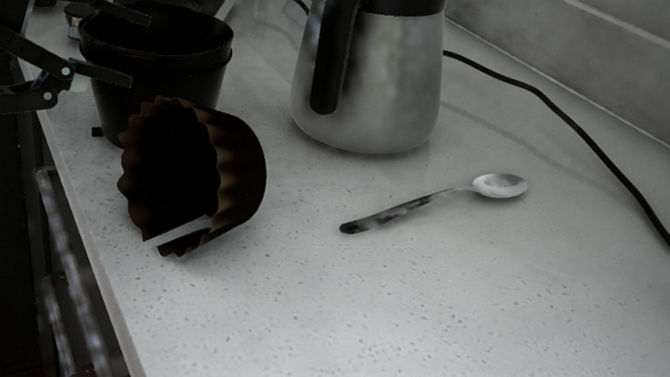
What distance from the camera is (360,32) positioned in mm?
686

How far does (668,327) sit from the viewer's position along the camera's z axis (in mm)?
557

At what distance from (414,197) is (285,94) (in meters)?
0.242

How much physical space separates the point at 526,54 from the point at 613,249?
0.460m

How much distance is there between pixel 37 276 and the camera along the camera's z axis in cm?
132.9

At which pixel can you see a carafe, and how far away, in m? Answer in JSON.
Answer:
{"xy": [341, 99], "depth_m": 0.711}

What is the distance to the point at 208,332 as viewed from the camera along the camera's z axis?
492mm

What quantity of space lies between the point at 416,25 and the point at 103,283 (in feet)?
1.173

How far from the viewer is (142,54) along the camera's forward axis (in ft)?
2.046

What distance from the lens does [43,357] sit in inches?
58.53

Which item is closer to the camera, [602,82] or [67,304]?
[602,82]

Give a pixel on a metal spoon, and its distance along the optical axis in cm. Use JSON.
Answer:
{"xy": [498, 188], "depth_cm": 71.1}

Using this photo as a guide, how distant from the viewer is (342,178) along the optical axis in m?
0.696

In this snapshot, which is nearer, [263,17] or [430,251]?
[430,251]

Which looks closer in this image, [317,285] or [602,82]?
[317,285]

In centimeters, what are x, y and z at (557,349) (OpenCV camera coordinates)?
(15.5, 11.2, 52.0)

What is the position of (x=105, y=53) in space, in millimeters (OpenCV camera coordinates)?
(-194, -114, 632)

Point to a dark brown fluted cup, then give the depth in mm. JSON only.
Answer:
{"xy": [182, 164], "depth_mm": 620}

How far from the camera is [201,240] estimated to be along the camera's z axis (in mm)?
533

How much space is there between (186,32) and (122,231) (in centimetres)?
25.4
